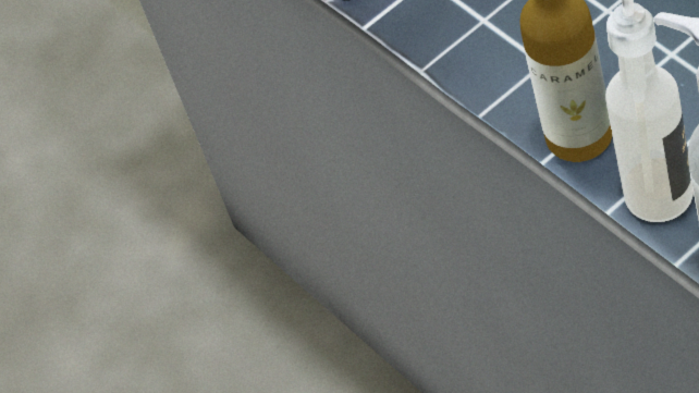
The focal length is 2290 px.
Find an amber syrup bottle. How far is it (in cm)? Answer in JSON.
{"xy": [576, 50], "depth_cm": 228.4}
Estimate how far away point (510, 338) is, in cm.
293.9
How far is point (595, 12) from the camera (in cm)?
254.7
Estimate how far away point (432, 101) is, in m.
2.60
